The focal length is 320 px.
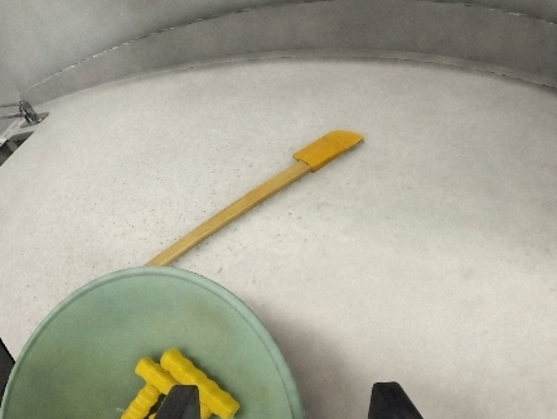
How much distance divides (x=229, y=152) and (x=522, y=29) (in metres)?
0.456

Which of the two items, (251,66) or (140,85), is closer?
(251,66)

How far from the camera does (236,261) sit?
0.807ft

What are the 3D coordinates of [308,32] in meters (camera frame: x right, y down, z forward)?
(0.052, -0.310, 0.497)

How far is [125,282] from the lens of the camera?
14.7 centimetres

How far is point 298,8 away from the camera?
468 mm

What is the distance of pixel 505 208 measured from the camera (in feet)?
0.721

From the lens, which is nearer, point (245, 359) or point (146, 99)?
point (245, 359)

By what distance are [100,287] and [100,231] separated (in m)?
0.204

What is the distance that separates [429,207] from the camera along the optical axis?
9.42 inches

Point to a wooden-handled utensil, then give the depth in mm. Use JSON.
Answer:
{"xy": [294, 173], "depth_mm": 291}

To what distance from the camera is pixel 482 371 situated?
0.476 ft

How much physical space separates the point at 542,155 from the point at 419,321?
23.8 centimetres

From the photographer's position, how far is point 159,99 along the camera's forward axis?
55.5 cm

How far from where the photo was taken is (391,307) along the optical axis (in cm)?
19.1

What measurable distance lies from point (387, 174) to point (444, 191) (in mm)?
53

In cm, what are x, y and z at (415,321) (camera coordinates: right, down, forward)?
(8.8, 6.9, 18.0)

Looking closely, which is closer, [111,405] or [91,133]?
[111,405]
